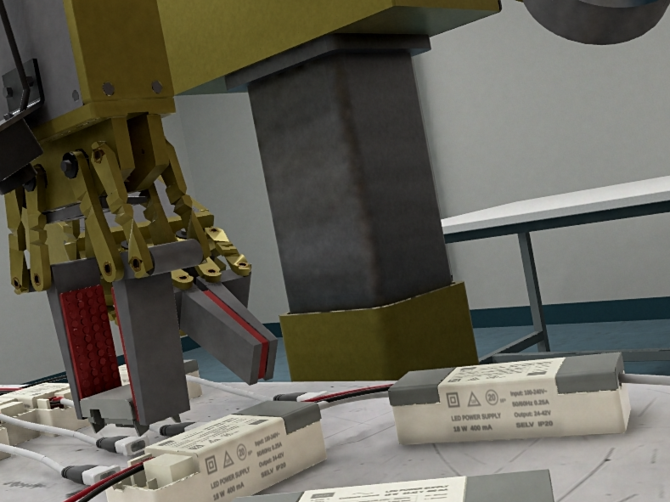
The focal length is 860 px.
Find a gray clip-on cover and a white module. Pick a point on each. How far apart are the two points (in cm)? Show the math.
Gray clip-on cover: pixel (97, 406), depth ≈ 36.8 cm
White module: pixel (503, 405), depth ≈ 39.4 cm
Difference in the image plane ≈ 18.2 cm
Depth difference = 39.4 - 36.8 = 2.6 cm
Distance = √(difference in the image plane² + depth difference²) = √(18.2² + 2.6²) = 18.4 cm
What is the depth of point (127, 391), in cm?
37.1
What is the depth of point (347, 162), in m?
0.774
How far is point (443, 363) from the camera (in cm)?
81.2
